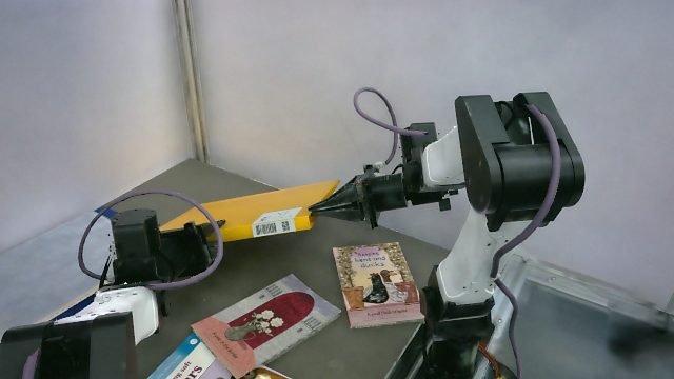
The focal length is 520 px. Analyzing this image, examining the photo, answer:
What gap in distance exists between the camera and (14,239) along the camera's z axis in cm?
97.8

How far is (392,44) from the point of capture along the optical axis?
0.929m

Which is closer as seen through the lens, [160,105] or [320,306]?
[320,306]

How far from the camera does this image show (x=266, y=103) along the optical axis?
1151 millimetres

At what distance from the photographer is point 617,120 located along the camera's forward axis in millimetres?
791

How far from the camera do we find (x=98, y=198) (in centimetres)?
111.8

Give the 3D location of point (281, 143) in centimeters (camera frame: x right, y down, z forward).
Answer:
(-12.5, -10.4, 118.3)

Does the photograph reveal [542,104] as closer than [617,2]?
Yes

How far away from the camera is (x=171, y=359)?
75.9 centimetres

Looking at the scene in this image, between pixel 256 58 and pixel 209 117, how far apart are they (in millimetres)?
239

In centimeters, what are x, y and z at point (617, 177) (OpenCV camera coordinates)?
(44.6, -1.9, 83.0)

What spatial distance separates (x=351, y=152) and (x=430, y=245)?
0.254 m

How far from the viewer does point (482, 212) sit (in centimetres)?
48.7

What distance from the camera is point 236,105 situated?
1203 millimetres

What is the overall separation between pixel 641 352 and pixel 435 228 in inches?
16.29

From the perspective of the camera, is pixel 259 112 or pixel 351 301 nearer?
pixel 351 301

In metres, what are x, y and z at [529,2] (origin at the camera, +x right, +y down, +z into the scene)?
(0.288, -0.280, 0.781)

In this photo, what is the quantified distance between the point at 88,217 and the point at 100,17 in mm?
393

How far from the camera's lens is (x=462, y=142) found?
0.524 m

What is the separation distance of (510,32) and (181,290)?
0.683 metres

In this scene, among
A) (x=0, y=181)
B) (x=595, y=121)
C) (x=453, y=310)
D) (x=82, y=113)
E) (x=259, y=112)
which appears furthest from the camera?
(x=259, y=112)

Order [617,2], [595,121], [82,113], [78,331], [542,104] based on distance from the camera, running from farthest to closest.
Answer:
[82,113], [595,121], [617,2], [542,104], [78,331]

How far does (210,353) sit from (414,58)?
0.592 m
